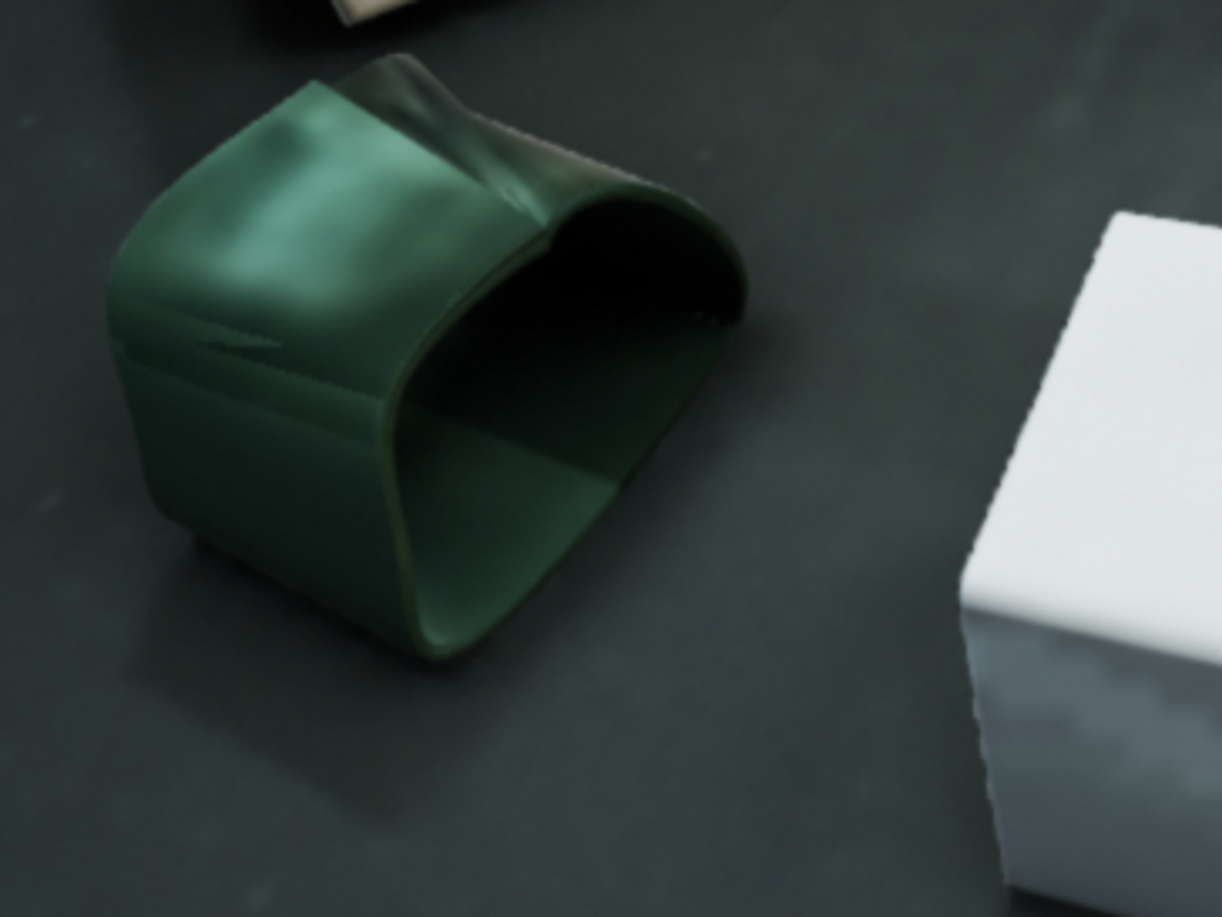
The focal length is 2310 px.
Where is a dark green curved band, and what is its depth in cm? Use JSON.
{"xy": [525, 317], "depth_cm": 22.0}
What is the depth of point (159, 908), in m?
0.18
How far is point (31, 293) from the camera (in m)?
0.23
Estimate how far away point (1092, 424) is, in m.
0.15
